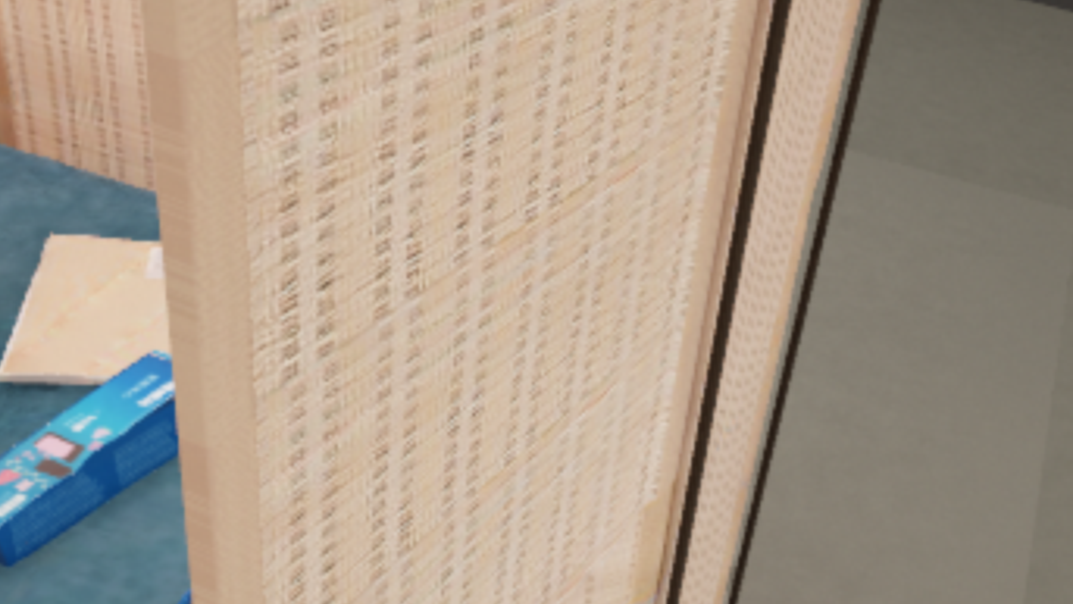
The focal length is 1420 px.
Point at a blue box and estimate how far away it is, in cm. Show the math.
Pixel: (79, 464)
Edges: (47, 423), (102, 505)
Span in the image = √((102 − 47)² + (505 − 423)²) = 99 px
Actual span ≈ 7.3 cm
Depth = focal length × actual span ÷ span in the image = 1420 × 7.3 ÷ 99 = 104.7 cm
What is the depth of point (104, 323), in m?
1.22
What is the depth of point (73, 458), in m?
1.03
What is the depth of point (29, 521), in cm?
99.8
